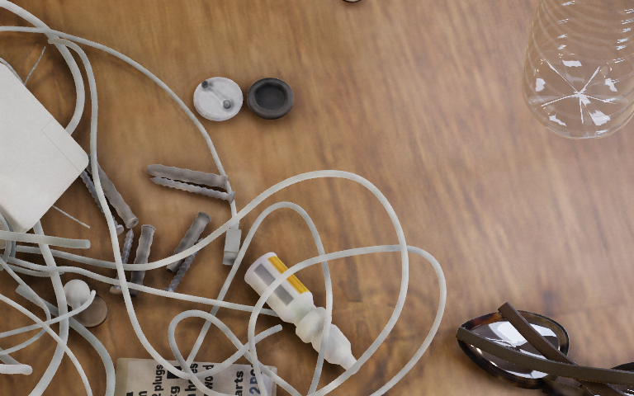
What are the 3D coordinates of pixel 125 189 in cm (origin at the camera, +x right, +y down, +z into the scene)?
(-10.1, -0.5, 105.8)

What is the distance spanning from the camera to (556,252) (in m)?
1.05

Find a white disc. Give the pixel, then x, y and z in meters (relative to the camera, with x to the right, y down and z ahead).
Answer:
(221, 91), at (-0.052, -0.058, 1.087)

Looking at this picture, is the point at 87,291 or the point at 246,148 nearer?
the point at 87,291

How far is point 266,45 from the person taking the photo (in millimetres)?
1111

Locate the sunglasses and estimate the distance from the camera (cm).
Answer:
[522,344], 101.5 cm

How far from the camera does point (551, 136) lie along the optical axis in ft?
3.57

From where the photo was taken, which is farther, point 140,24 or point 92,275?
point 140,24

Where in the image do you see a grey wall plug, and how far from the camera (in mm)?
(181,176), 1056 mm

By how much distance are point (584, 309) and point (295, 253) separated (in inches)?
6.00

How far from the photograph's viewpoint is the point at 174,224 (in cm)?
104.8

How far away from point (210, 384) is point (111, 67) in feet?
0.67

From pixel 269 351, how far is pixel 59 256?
0.389ft

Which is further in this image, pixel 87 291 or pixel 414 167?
pixel 414 167

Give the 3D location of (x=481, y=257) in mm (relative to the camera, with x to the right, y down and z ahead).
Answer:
(86, 31, 1047)

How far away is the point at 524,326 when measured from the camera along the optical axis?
1.01 meters

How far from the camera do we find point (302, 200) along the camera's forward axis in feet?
3.48

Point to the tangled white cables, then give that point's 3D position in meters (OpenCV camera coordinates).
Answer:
(77, 291), at (-0.120, 0.047, 1.004)

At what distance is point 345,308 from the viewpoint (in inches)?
40.44

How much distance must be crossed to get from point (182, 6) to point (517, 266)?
0.797ft

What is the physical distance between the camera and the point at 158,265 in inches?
40.01
